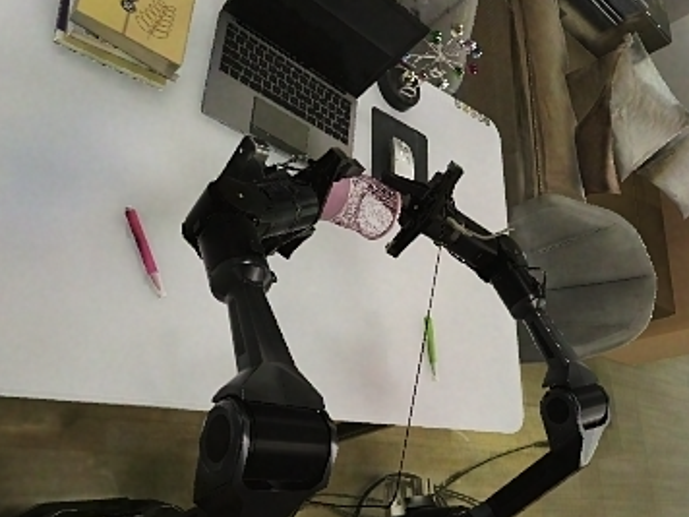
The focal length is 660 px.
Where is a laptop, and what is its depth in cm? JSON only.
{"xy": [326, 39], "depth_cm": 115.3}
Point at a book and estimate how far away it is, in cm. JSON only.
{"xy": [105, 59], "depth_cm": 91.6}
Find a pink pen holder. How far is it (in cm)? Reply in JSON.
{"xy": [333, 213], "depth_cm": 87.0}
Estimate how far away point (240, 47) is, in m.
1.094
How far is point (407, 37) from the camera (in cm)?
116.4
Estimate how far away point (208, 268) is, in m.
0.603
